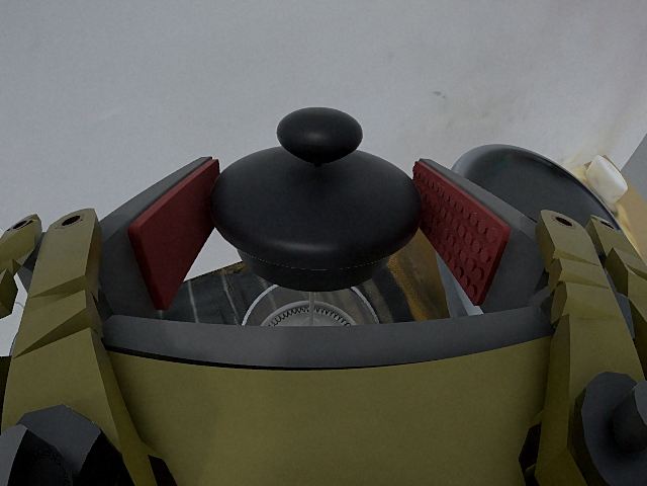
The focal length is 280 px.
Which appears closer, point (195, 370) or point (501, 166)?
point (195, 370)

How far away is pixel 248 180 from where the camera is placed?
8.1cm

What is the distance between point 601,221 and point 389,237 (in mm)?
56

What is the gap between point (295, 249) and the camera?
65mm

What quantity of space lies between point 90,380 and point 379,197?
0.247 feet

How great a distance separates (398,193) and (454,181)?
0.02 metres

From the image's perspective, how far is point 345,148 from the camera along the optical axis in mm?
74

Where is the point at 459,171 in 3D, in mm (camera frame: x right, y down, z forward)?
(130, -68, 238)

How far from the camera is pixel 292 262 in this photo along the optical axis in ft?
0.22

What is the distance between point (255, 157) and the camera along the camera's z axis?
0.10m

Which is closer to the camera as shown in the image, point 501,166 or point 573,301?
point 573,301

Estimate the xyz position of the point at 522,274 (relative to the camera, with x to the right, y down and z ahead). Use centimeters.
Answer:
(3.9, 0.6, 4.5)

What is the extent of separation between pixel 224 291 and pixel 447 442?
0.31m

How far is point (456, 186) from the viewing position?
2.78 inches

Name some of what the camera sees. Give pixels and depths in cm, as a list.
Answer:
- french press plunger (349, 209): 7.2 cm

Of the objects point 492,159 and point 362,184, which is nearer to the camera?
point 362,184

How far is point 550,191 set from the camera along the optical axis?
0.29m

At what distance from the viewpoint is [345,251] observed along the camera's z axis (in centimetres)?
6.5
